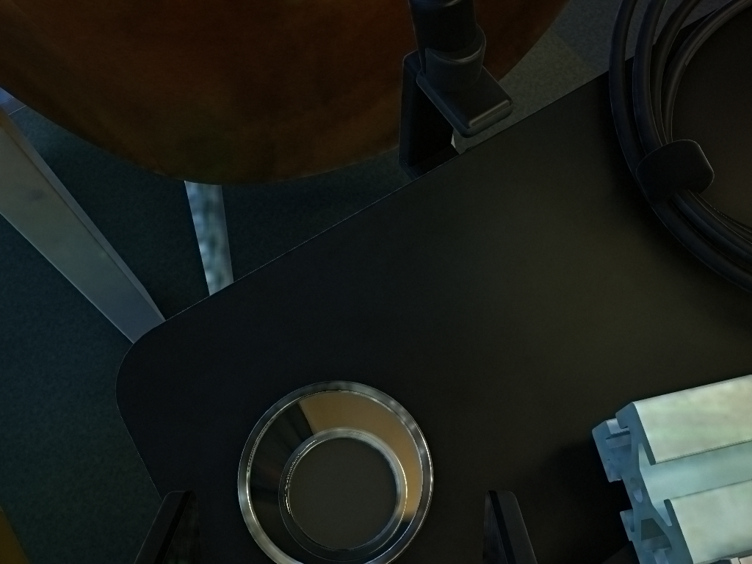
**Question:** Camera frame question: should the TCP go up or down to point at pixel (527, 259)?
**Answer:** up

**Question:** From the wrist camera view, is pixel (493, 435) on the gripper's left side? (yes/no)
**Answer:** no

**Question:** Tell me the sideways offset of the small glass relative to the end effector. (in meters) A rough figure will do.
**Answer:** left 0.01 m

